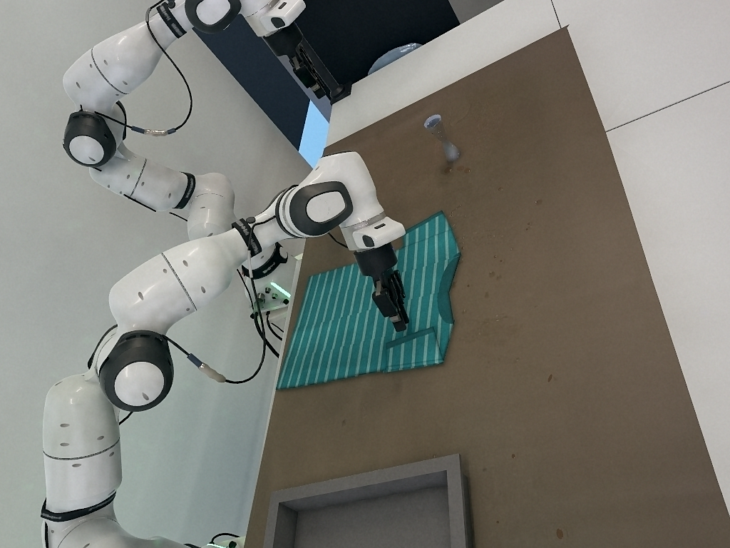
Which of these two is further from the camera: the hourglass-shaped container at <450, 150>, the surface at <438, 38>?
a: the hourglass-shaped container at <450, 150>
b: the surface at <438, 38>
b
Which of these two is further from the camera: the surface at <656, 409>, the surface at <180, 182>?
a: the surface at <180, 182>
b: the surface at <656, 409>
a
Which of these two is further from the camera: the surface at <555, 481>, the surface at <564, 235>?
a: the surface at <555, 481>
b: the surface at <564, 235>
b
Give me the range from the camera to the surface at <408, 434>.
a: 39 inches
b: 56 inches
c: 80 inches
d: 115 inches
a
Say how far the hourglass-shaped container at <450, 150> is from the surface at <564, 235>.
a: 17 inches
b: 28 inches
a
